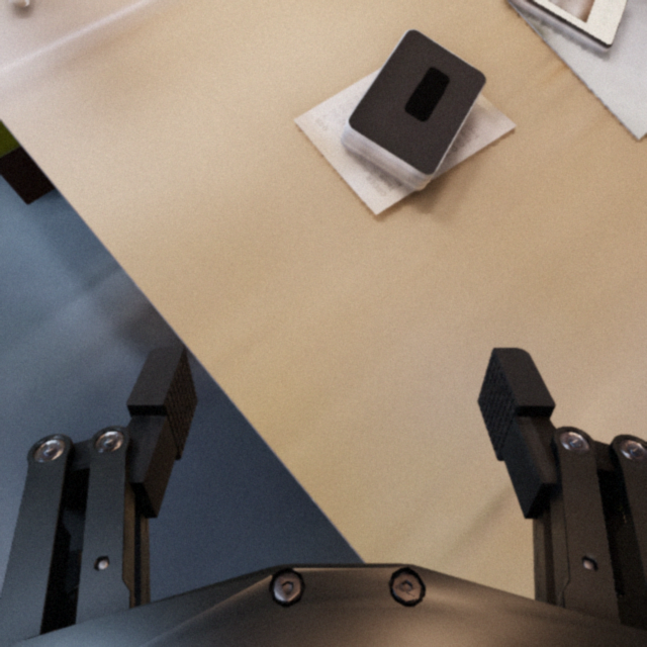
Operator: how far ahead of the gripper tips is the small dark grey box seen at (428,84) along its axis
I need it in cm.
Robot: 22.9 cm
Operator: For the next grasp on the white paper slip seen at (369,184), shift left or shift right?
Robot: right
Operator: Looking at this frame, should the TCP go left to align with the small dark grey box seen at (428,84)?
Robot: no
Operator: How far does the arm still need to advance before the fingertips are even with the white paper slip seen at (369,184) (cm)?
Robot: 18.9 cm
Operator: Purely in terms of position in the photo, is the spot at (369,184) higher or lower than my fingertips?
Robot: higher
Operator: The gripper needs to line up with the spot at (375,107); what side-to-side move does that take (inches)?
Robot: right by 1.0 in
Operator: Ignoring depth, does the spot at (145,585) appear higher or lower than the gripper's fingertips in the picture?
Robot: lower
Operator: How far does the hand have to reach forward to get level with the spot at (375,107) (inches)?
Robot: 8.2 in
